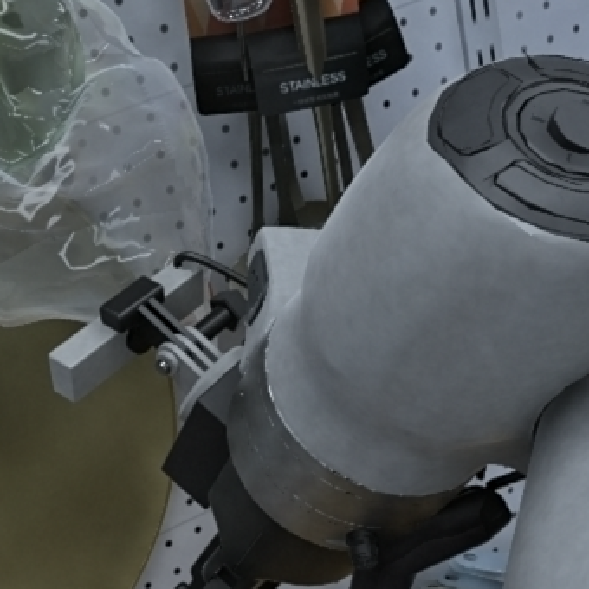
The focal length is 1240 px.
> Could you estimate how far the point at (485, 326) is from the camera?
0.335 m.
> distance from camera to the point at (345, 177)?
0.787 m.
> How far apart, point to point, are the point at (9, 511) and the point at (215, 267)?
0.363 m.
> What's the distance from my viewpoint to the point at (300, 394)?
0.400 m.
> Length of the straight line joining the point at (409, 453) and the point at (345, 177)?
0.415 m.
